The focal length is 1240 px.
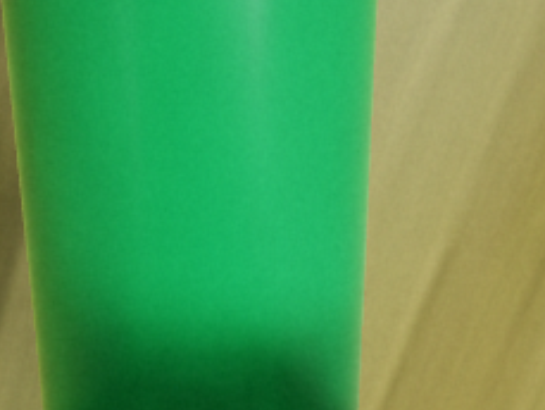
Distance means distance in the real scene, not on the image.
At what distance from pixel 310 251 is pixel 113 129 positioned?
0.018m

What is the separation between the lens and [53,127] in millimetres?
93

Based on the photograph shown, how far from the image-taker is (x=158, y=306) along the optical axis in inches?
3.73

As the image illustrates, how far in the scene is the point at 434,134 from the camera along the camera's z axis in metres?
0.232

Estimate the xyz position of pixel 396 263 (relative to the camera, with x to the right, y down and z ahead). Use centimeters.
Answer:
(2.4, 1.1, 24.1)

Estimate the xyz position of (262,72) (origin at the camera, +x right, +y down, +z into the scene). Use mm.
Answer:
(-1, -9, 89)

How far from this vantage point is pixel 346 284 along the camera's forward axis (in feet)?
0.334

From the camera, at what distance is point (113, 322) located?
9.7 cm

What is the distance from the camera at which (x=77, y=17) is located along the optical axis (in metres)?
0.088

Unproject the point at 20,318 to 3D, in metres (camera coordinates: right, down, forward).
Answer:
(-0.045, 0.020, 0.217)

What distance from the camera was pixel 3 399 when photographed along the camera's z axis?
22.2cm

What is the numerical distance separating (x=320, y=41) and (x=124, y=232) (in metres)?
0.020

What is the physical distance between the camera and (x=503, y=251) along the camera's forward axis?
0.816 ft

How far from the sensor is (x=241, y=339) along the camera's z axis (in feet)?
0.317
